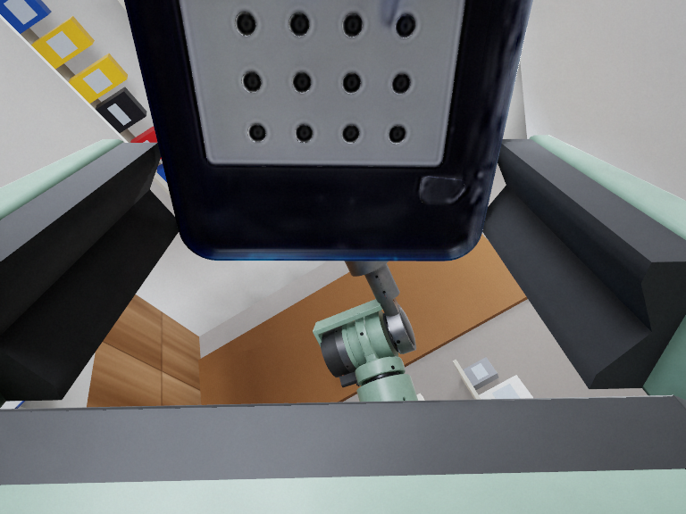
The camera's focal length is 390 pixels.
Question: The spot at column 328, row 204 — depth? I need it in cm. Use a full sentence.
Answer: The z-distance from the camera to the spot at column 328, row 204 is 9.4 cm.

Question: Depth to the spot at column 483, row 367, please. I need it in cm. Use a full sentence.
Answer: From the viewpoint of this photo, the spot at column 483, row 367 is 184.7 cm away.

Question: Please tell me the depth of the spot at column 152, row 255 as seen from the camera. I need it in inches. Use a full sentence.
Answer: The spot at column 152, row 255 has a depth from the camera of 3.2 in.

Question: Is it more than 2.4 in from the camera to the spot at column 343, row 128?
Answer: yes

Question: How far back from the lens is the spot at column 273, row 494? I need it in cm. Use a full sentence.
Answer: The spot at column 273, row 494 is at a depth of 2.2 cm.

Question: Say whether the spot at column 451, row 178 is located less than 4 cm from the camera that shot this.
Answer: no

